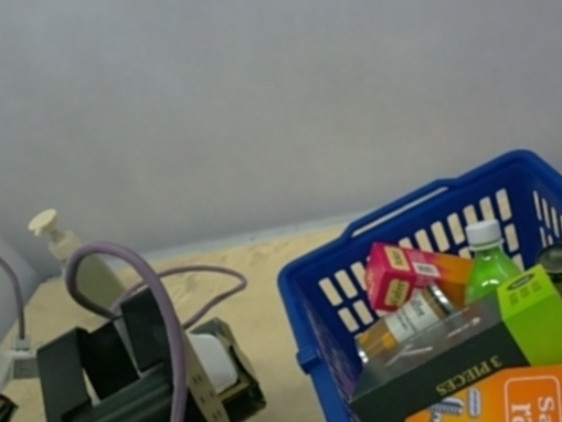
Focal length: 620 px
I need to know: is the point at (320, 328) over 100 centimetres from the camera?
A. Yes
B. No

B. No

I need to know: is the point at (489, 56) over 37 centimetres from the camera?
A. Yes
B. No

A. Yes

I need to know: is the point at (296, 137) over 200 centimetres from the camera?
A. Yes
B. No

B. No

I need to know: is the point at (103, 136) over 52 centimetres from the camera?
A. No
B. Yes

B. Yes

I need to know: is the point at (532, 167) over 30 centimetres from the camera?
A. Yes
B. No

A. Yes

